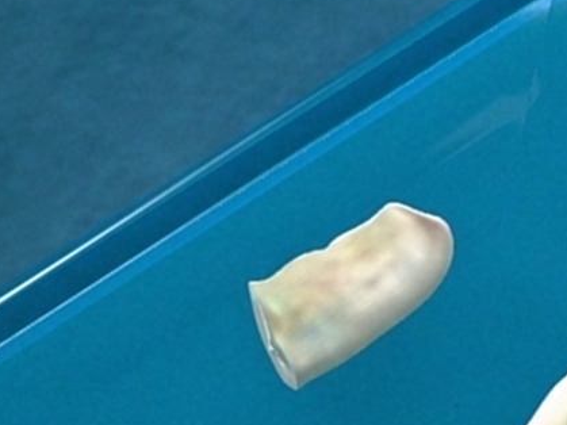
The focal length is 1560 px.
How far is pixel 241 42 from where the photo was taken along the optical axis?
26.0 cm

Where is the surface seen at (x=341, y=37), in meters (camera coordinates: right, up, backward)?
(0.010, 0.029, -0.255)

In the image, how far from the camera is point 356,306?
20.2cm

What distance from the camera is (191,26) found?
26.5 centimetres

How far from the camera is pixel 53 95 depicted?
0.862 feet

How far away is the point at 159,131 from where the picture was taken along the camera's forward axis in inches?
9.92

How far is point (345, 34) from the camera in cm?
25.6

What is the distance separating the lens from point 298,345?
0.200 m

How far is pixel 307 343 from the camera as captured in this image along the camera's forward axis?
0.200 metres

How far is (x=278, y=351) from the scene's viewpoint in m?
0.202
